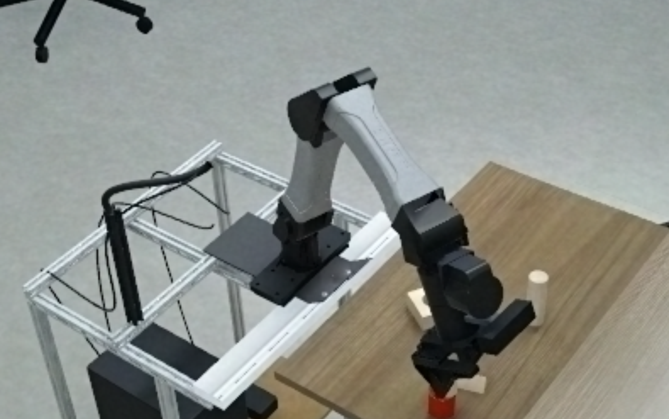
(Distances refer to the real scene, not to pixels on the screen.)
A straight line from point (x=646, y=319) to point (x=441, y=396) would be 0.30 m long.
A straight line from point (x=510, y=194) to point (x=647, y=372) would be 0.57 m long.
A straight line from point (x=176, y=377) to point (x=466, y=214) would be 0.58 m long.
